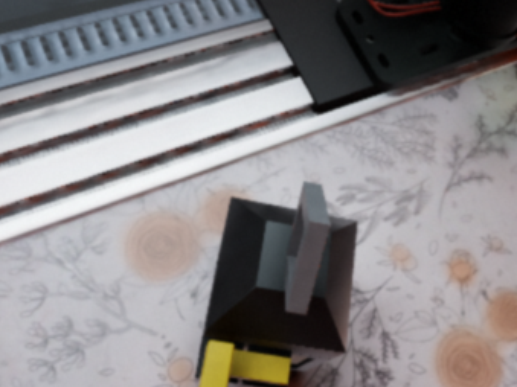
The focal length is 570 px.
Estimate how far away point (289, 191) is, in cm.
33.7
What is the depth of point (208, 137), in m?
0.337
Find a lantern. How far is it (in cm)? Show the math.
Position in the image: (267, 294)
Opposite edges: (210, 292), (349, 315)
Apparent size = √((349 − 210)² + (315 − 292)²) = 141 px
Real size ≈ 5.6 cm
Depth = focal length × real size / apparent size = 570 × 5.6 / 141 = 22.6 cm
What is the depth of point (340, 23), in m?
0.382
